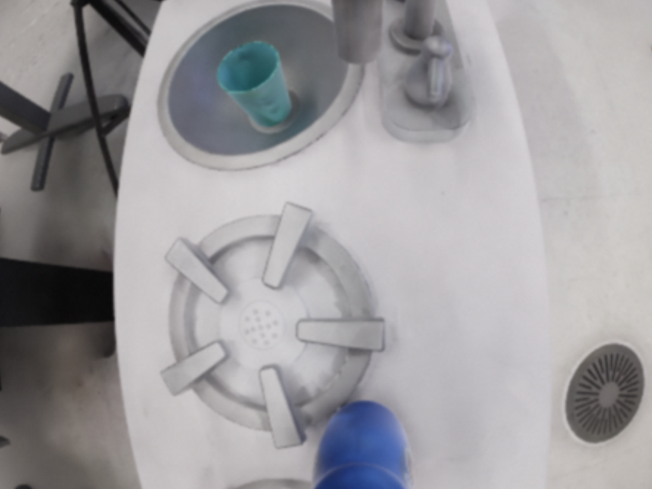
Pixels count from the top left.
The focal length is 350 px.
spatial distance the point at 580,382 to the faucet handle at 433,90 (m) = 0.704
depth at the faucet handle at 433,90 (m) = 0.154
distance camera to the blue detergent bottle at 358,445 (m) = 0.131
the point at 433,190 depth (from camera) (m) = 0.209
sensor-to-point at 277,436 distance (m) = 0.175
